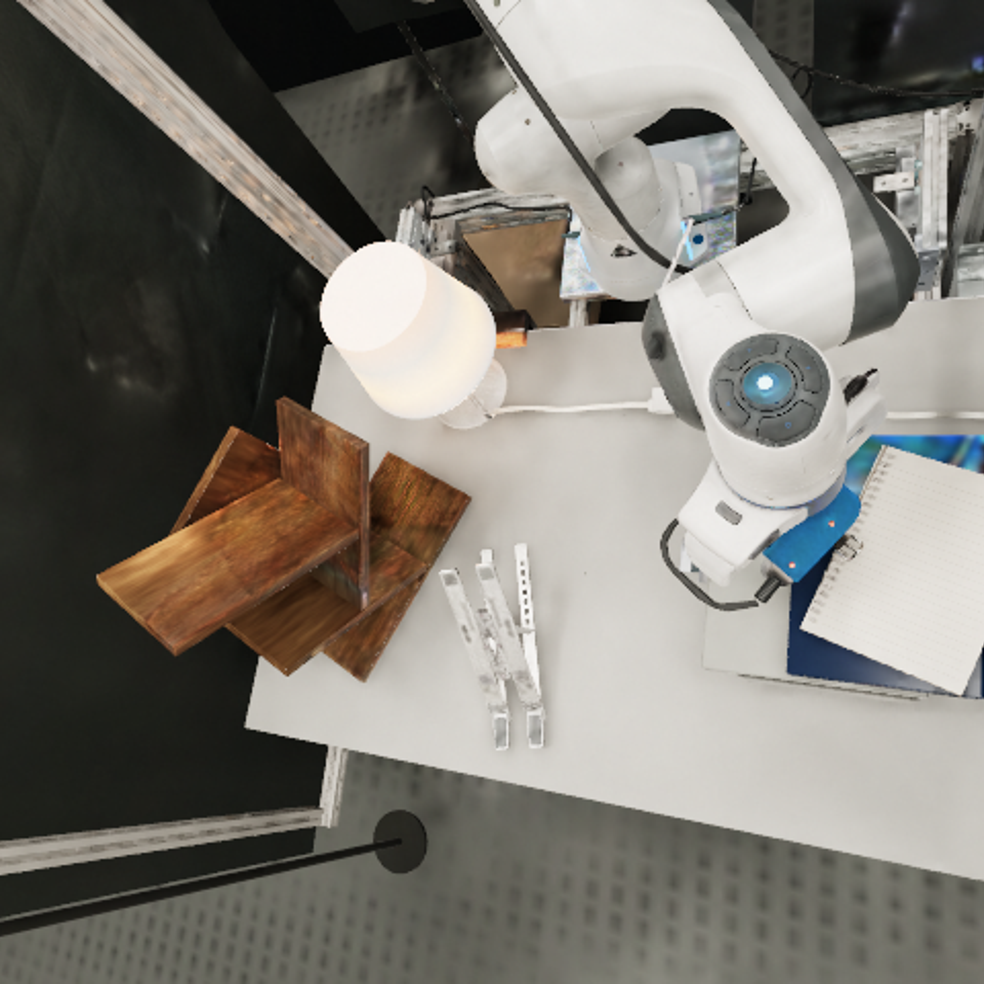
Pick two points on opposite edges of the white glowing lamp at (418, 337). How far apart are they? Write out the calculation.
Actual span ≈ 18.3 cm
Edge pixels: (358, 380), (479, 295)
Apparent span = sqrt((479 - 358)^2 + (380 - 295)^2) = 148 px
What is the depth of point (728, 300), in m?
0.549
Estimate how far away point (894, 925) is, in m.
1.465
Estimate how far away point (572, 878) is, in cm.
173.3
